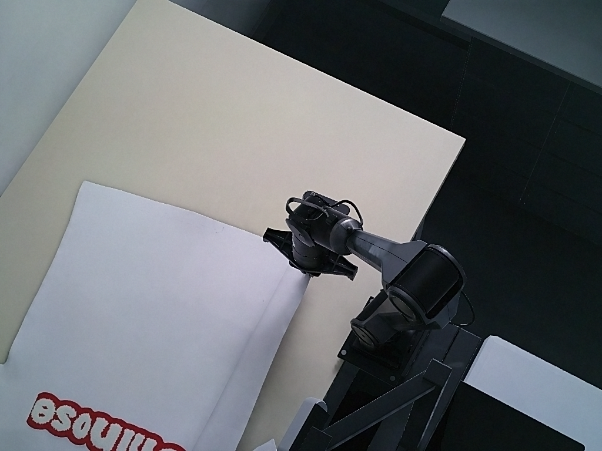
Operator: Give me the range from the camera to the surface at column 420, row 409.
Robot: About 1.61 m
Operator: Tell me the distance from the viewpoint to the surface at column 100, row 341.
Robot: About 1.98 m
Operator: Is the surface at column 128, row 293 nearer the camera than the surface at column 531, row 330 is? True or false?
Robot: True
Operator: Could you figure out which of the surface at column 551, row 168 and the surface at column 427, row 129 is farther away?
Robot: The surface at column 551, row 168
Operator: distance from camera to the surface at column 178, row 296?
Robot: About 2.00 m
